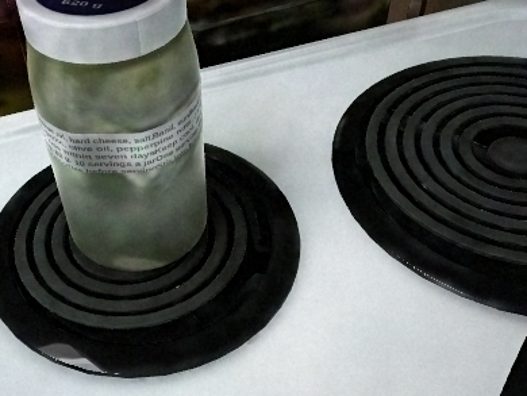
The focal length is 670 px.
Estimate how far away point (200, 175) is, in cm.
35.8
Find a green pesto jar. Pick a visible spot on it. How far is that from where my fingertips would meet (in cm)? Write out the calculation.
Where the fingertips would meet: pixel (149, 285), depth ≈ 8.7 cm
Green pesto jar: pixel (139, 135), depth ≈ 30.5 cm
Forward = object depth - fingertip depth = 30.5 - 8.7 = 21.8 cm
Right of the fingertips ≈ -1.5 cm
Down from the fingertips ≈ -4.7 cm
Distance = sqrt(forward^2 + right^2 + down^2) = sqrt(21.8^2 + (-1.5)^2 + (-4.7)^2) = 22.4 cm
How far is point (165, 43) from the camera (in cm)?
28.7
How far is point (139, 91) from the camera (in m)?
0.291
